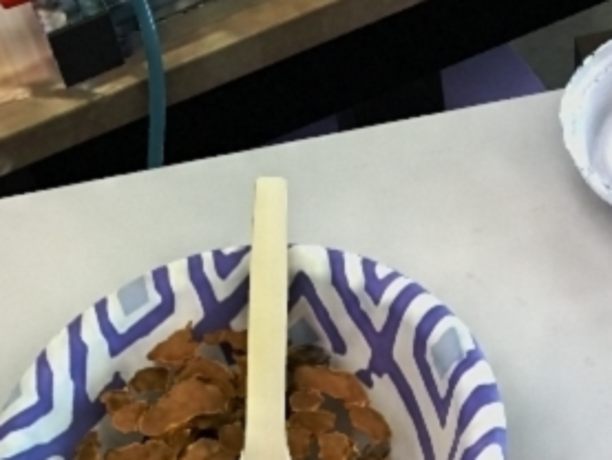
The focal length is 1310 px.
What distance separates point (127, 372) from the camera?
409mm

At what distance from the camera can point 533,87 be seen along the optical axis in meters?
1.361

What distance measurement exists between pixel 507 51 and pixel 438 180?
96.0 cm

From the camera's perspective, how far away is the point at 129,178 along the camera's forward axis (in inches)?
19.66

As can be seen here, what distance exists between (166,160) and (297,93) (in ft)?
0.286

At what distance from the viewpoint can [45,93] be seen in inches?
29.06

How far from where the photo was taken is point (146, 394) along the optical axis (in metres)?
0.413

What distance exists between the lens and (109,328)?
1.326 ft

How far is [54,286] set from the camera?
0.469 meters

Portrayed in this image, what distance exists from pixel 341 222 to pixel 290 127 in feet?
1.141

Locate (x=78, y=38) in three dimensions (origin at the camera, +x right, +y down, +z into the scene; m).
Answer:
(-0.124, -0.103, 0.720)

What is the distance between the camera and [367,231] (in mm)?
461

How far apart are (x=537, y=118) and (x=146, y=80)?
30.7 cm

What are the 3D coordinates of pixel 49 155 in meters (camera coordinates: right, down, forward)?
(-0.144, -0.041, 0.739)
